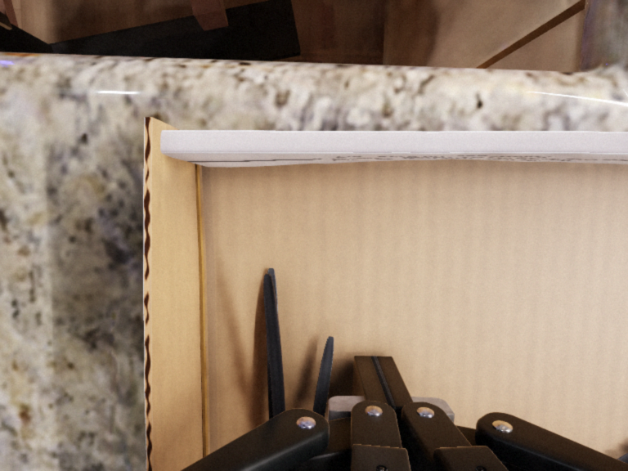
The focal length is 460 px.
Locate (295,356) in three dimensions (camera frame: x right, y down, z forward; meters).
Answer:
(-0.007, 0.045, 0.167)

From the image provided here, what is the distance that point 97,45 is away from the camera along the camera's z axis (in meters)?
0.891

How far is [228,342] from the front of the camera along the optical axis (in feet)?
0.545

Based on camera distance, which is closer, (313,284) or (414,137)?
(414,137)

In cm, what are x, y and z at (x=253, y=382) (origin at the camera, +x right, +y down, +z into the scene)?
(-2.2, 5.4, 16.8)

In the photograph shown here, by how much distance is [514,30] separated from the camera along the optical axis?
0.321m

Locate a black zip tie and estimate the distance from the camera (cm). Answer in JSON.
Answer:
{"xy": [272, 330], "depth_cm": 14.9}

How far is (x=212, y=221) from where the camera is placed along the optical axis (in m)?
0.161

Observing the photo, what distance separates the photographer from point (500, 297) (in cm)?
16.6

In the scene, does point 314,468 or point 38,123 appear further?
point 38,123

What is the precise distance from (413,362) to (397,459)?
77 mm

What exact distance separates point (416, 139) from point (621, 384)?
13.0 centimetres

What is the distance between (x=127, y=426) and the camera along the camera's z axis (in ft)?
0.564

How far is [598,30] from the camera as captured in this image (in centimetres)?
17.0

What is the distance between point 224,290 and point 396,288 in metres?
0.062

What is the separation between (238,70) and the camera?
0.525 ft

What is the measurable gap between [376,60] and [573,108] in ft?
2.908
